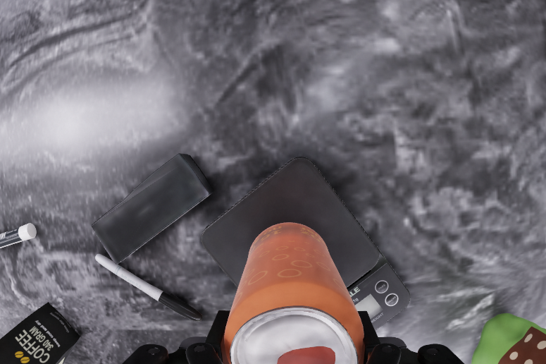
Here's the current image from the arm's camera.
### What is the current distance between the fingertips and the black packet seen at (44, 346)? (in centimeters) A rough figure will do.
roughly 32 cm

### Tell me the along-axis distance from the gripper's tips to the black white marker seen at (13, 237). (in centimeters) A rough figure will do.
roughly 15 cm

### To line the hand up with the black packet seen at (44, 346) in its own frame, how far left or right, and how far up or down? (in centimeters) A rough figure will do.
left by 28 cm and down by 11 cm

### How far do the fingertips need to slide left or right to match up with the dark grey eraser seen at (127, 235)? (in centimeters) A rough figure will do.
left by 16 cm

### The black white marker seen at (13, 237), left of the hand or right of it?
left

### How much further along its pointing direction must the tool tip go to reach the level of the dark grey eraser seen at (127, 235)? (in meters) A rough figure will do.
roughly 0.14 m

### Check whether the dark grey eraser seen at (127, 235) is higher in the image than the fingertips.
yes

